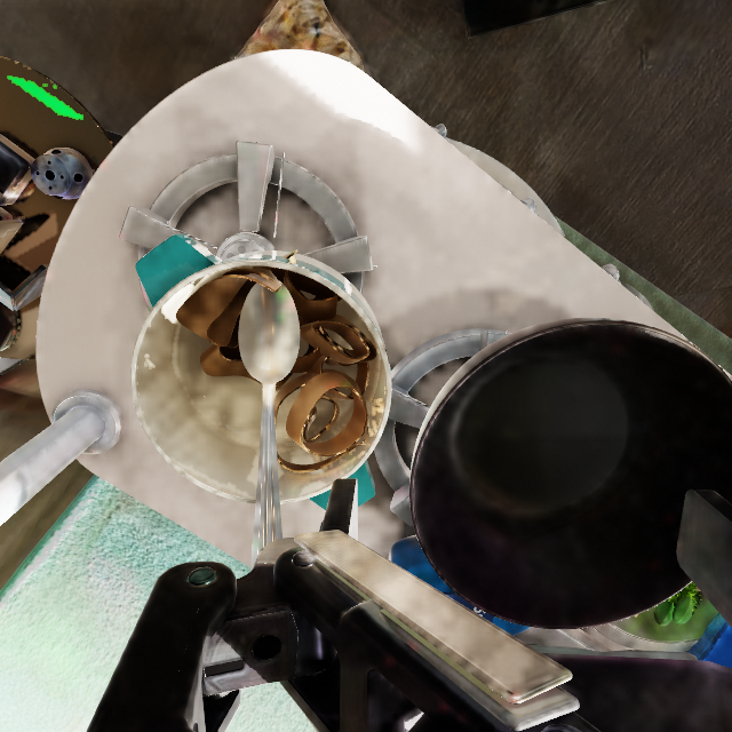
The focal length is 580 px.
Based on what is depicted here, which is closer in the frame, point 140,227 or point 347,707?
point 347,707

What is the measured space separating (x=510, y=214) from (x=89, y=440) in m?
0.285

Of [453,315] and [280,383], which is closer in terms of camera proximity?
[280,383]

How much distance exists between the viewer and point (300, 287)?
11.93 inches

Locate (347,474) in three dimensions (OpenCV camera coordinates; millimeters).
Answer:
(-9, 54, 288)

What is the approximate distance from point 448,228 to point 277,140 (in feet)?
0.358

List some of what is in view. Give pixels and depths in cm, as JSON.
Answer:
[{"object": "spoon", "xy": [269, 320], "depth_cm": 29.6}, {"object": "brown curled strip", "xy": [305, 469], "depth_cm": 30.7}]

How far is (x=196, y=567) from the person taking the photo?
0.107 metres

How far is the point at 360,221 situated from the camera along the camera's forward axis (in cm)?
33.7

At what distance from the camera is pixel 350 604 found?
0.315 ft

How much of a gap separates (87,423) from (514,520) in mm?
267

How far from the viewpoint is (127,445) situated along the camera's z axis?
38.0cm

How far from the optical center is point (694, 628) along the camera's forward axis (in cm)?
43.6

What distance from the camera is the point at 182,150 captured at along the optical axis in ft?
1.064

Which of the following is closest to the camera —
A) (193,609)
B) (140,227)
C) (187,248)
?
(193,609)

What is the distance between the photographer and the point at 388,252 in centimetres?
34.2

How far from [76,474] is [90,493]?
14.12 inches

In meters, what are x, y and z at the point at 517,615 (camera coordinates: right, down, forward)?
(0.082, 0.135, 0.313)
